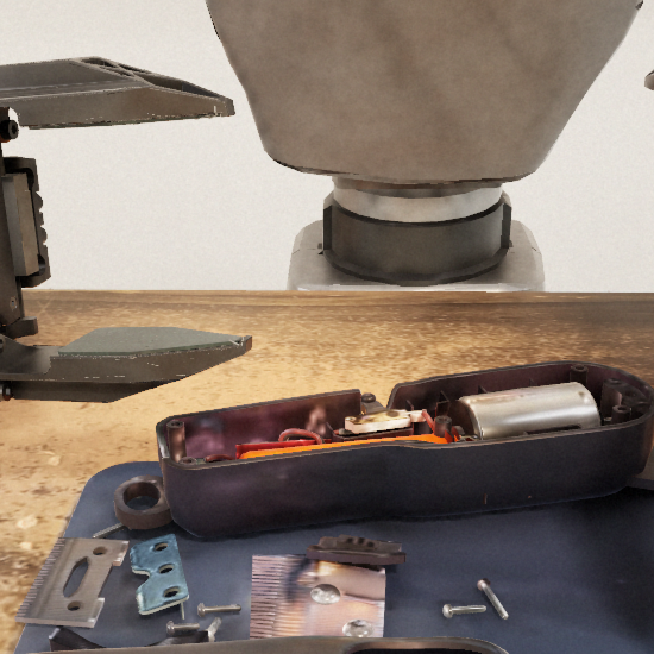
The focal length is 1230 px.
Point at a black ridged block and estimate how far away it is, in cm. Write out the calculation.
Location: (363, 549)
Endpoints: (310, 545), (406, 558)
Apparent span = sqrt((406 - 310)^2 + (558 - 545)^2) = 97 px
Real span ≈ 2.9 cm
Distance from the camera = focal length * real span / apparent span = 1230 * 2.9 / 97 = 36.8 cm
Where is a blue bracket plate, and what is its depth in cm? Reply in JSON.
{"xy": [143, 553], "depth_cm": 36.4}
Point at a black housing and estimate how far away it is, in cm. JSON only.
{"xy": [551, 442], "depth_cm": 35.9}
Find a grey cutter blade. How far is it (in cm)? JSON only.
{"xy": [43, 591], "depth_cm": 35.4}
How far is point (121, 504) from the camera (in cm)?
37.2
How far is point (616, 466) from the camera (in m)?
0.366
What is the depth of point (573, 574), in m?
0.350
